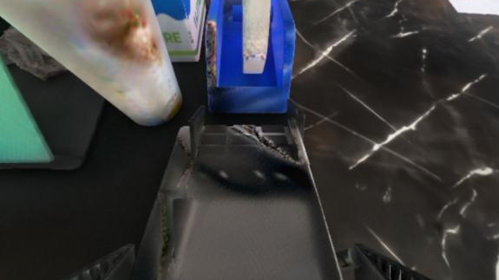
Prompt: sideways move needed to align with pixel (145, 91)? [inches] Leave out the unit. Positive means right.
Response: -2.5

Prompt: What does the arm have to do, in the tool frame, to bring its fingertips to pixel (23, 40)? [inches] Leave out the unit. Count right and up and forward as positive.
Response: [-7.1, 5.2, 2.0]

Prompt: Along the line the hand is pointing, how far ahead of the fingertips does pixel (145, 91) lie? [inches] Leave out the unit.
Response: 0.7

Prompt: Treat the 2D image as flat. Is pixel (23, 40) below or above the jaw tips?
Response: Above.

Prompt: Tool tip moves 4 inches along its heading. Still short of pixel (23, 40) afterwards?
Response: No.

